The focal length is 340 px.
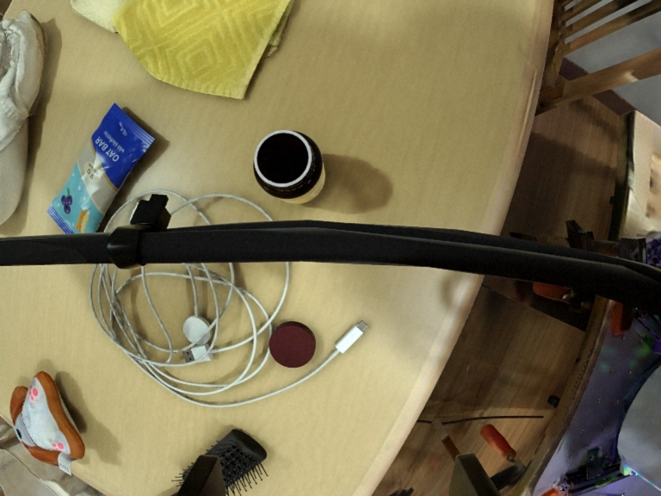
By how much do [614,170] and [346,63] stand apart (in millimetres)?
1355

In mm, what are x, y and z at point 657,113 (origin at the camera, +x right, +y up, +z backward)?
(1274, 525, -830)

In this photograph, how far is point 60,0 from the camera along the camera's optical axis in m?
0.270

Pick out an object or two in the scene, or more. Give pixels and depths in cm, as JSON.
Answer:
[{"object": "blue snack packet", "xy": [88, 178], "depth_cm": 26.5}, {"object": "black hair brush", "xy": [233, 462], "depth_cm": 28.2}, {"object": "brown bottle", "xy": [281, 154], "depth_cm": 27.1}, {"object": "white charging cable", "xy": [221, 313], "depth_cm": 27.9}]

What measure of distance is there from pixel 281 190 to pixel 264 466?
28.4 centimetres

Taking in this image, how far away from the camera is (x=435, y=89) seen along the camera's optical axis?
0.914 feet

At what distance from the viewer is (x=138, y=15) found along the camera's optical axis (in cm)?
25.0

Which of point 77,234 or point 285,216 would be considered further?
point 285,216

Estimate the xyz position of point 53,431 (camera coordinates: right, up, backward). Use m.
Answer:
(-0.307, -0.204, -0.254)

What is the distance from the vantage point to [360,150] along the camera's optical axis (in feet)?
0.931

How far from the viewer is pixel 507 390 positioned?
1089 mm

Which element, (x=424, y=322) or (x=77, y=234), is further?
(x=424, y=322)

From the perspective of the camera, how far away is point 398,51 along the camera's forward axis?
0.276 metres

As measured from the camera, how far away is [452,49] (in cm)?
27.5

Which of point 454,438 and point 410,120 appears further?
point 454,438

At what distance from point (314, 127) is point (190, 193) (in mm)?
124

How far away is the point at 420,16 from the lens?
27.3cm

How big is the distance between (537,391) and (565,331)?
0.839ft
